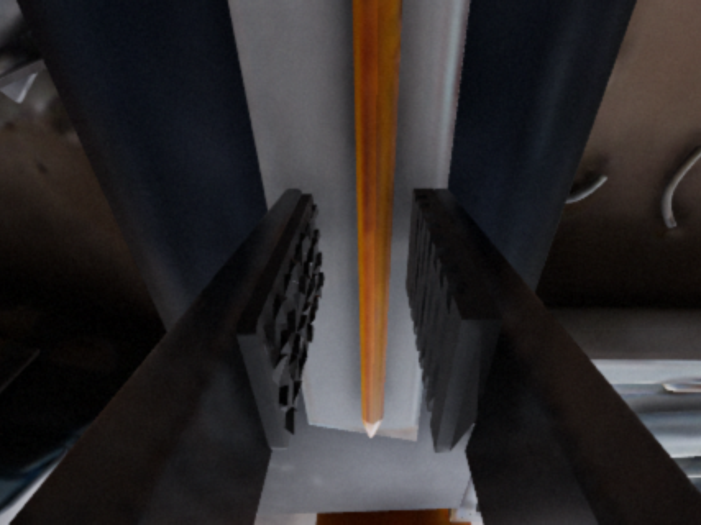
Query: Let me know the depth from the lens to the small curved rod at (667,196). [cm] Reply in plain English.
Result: From where the picture was taken, the small curved rod at (667,196) is about 10.8 cm away.
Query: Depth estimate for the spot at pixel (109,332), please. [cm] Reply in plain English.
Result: The estimated depth of the spot at pixel (109,332) from the camera is 15.2 cm.
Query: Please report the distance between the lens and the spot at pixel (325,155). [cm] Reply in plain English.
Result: The spot at pixel (325,155) appears at a camera distance of 6.6 cm.
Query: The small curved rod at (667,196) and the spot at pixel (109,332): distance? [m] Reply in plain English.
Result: Straight-line distance, the small curved rod at (667,196) to the spot at pixel (109,332): 0.236 m.
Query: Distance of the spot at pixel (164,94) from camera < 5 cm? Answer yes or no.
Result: No.
